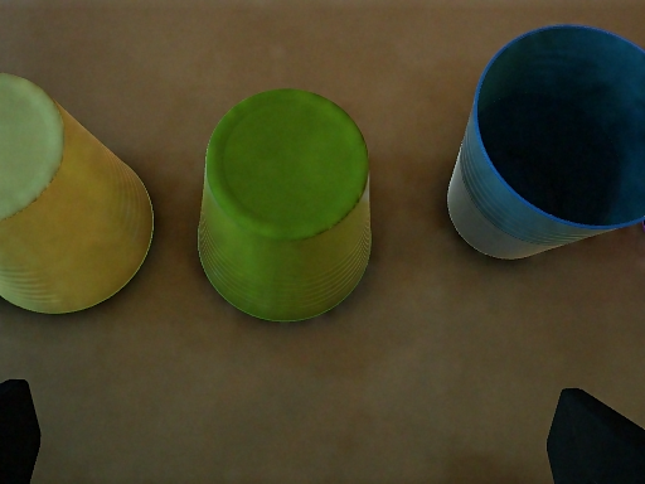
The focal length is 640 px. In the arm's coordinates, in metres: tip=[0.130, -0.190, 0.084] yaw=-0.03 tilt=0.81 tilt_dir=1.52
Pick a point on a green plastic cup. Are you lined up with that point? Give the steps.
Green plastic cup: pixel (277, 146)
Where the gripper would land if lowered vertically: (285, 424)
Gap right in the image ≈ -0.007 m
Gap up in the image ≈ 0.085 m
Image right, in the arm's axes = (cos(yaw), sin(yaw)) = (cos(-0.03), sin(-0.03)) = (1.000, -0.030)
Image up, in the arm's axes = (-sin(yaw), cos(yaw)) = (0.030, 1.000)
Move = gap right × image right + gap up × image up = -0.007 × (1.000, -0.030) + 0.085 × (0.030, 1.000) = (-0.004, 0.085) m
Goal = tip + move = (0.130, -0.190) + (-0.004, 0.085) = (0.126, -0.105) m
Distance to move = √((-0.004)² + 0.085²) = 0.085 m
Lined up (within 0.02 m)? 0.085 ≥ 0.02, so no
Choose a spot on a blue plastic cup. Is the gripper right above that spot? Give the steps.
Blue plastic cup: pixel (548, 168)
Where the gripper would land if lowered vertically: (285, 424)
Gap right in the image ≈ 0.099 m
Gap up in the image ≈ 0.098 m
Image right, in the arm's axes = (cos(yaw), sin(yaw)) = (cos(-0.03), sin(-0.03)) = (1.000, -0.030)
Image up, in the arm's axes = (-sin(yaw), cos(yaw)) = (0.030, 1.000)
Move = gap right × image right + gap up × image up = 0.099 × (1.000, -0.030) + 0.098 × (0.030, 1.000) = (0.102, 0.095) m
Goal = tip + move = (0.130, -0.190) + (0.102, 0.095) = (0.232, -0.095) m
Distance to move = √(0.102² + 0.095²) = 0.139 m
Lined up (within 0.02 m)? 0.139 ≥ 0.02, so no
